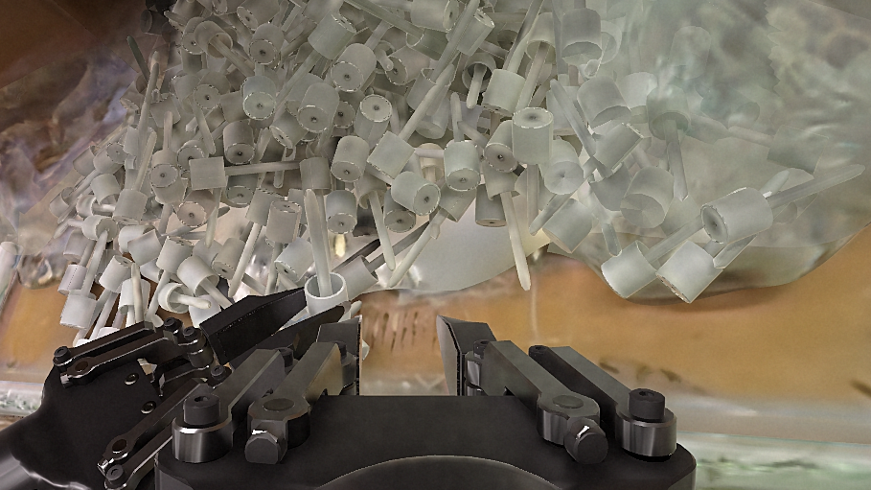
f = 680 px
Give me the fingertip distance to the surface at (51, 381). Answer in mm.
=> about 164 mm
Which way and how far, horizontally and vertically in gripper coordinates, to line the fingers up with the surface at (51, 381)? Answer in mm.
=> 147 mm left; 42 mm down
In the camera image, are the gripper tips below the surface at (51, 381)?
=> no
